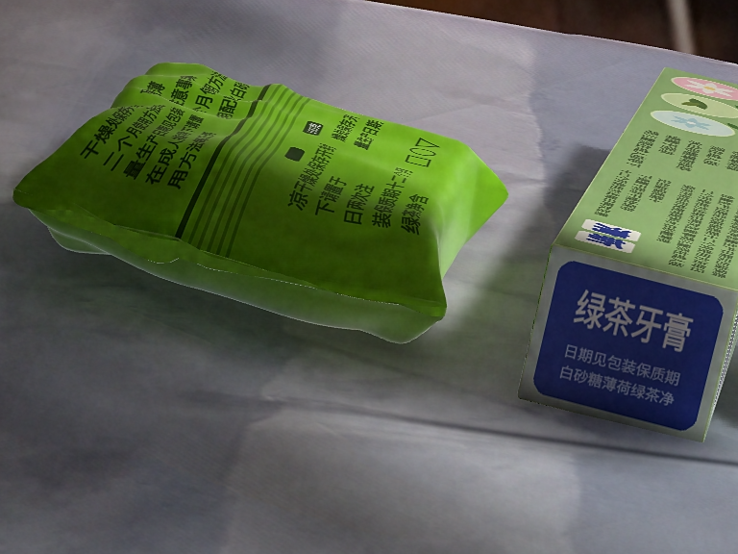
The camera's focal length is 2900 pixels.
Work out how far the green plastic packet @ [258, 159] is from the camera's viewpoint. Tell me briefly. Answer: It's roughly 566 mm from the lens.
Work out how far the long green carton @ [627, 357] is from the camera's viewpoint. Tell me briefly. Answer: It's roughly 541 mm from the lens.
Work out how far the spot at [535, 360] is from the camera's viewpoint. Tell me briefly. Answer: It's roughly 545 mm from the lens.
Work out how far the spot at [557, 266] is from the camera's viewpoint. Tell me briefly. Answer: It's roughly 539 mm from the lens.
